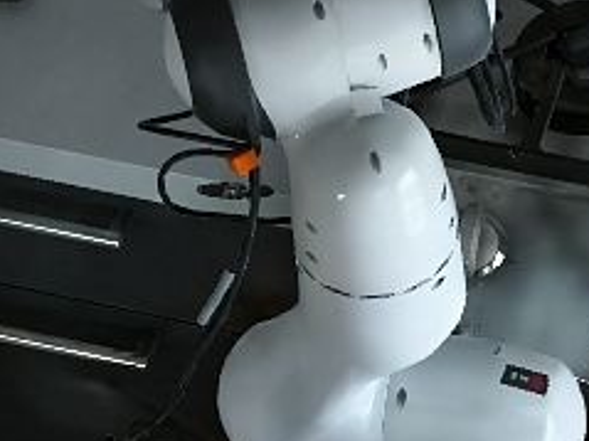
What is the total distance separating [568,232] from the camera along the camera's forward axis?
4.368 m

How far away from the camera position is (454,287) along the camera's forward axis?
3.905 m

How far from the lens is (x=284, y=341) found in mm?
3991

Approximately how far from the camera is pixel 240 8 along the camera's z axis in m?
3.807

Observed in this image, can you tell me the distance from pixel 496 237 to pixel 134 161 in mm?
304

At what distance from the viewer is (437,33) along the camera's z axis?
381.5 centimetres

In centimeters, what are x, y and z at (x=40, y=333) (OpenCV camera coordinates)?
(-20.3, 9.1, 468.4)

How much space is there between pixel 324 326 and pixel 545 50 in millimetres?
652

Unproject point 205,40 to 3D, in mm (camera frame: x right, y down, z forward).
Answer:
(-58, -117, 3802)

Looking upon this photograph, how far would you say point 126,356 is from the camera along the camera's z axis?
4660 mm

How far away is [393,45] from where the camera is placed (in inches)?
150.04

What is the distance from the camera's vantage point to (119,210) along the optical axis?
4.550 metres

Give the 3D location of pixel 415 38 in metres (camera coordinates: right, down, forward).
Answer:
(0.079, -0.119, 3.814)

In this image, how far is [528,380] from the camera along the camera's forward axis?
3.988 meters
